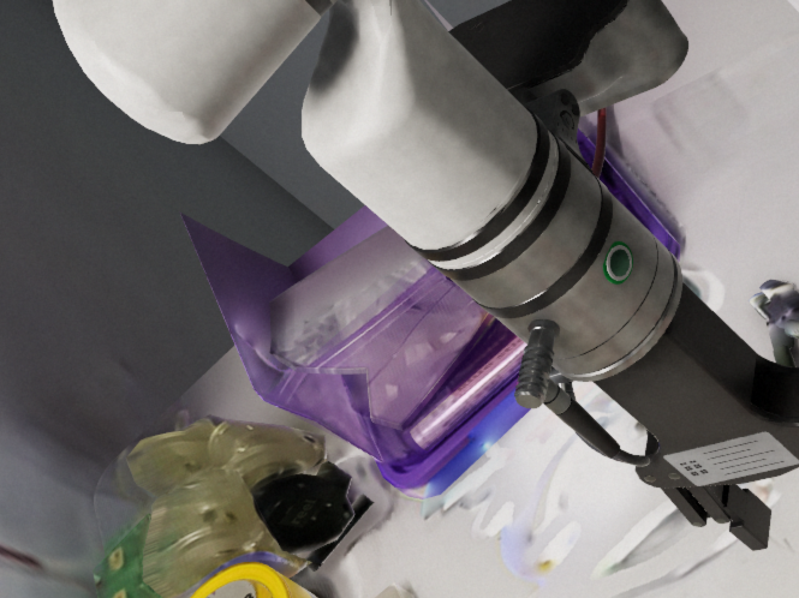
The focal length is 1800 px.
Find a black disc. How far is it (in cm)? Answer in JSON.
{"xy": [308, 527], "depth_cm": 95.7}
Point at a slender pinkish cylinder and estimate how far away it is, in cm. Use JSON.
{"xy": [465, 394], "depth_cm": 95.3}
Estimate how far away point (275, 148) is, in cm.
215.9
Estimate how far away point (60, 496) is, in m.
1.190
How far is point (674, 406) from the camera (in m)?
0.647
